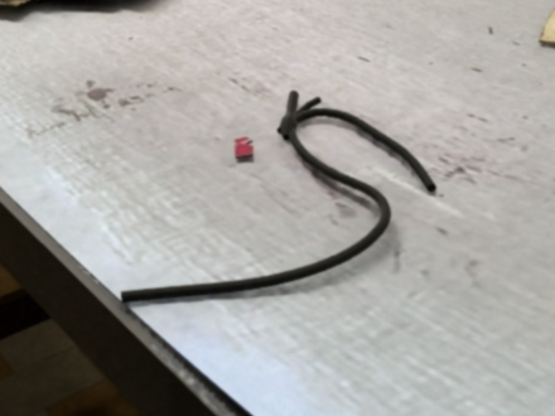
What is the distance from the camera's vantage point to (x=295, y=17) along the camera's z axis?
512 mm

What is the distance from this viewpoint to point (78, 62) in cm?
46.6

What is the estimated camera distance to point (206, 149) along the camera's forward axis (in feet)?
1.269

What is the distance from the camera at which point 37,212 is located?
349mm

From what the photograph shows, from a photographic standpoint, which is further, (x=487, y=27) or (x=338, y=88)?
(x=487, y=27)

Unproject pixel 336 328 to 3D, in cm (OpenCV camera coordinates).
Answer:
(1.7, 3.5, 28.2)

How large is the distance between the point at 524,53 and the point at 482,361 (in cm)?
24.1

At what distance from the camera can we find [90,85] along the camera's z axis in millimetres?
443

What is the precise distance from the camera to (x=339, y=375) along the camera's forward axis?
0.861 ft

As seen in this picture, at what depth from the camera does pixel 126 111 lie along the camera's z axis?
0.418 meters

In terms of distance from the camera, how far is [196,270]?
314 millimetres

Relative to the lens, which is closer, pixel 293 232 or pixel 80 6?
pixel 293 232

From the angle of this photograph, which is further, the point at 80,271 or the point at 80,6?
the point at 80,6

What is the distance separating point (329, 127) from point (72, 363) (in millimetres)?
1364

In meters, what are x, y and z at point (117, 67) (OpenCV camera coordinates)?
(-0.076, -0.067, 0.460)

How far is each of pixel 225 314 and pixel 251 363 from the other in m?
0.026

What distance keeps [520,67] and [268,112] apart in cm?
12.6
